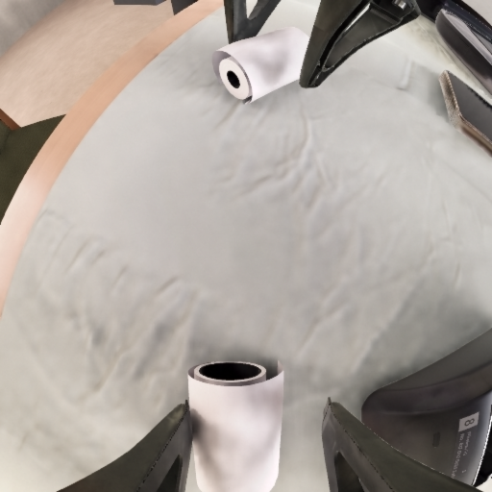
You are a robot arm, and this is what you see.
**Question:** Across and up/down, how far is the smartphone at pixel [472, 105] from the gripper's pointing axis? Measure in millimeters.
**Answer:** right by 204; up by 177

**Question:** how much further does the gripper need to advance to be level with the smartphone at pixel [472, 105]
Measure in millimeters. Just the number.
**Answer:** 93

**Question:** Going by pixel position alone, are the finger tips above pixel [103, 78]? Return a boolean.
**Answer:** False

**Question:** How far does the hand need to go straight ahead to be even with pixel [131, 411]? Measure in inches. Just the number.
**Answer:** 0.5

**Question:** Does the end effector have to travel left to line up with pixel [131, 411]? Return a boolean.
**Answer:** True

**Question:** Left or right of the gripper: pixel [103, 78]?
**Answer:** left

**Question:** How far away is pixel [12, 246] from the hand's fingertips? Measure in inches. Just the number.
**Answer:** 6.8

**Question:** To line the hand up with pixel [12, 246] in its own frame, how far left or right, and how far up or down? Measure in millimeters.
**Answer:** left by 157; up by 55

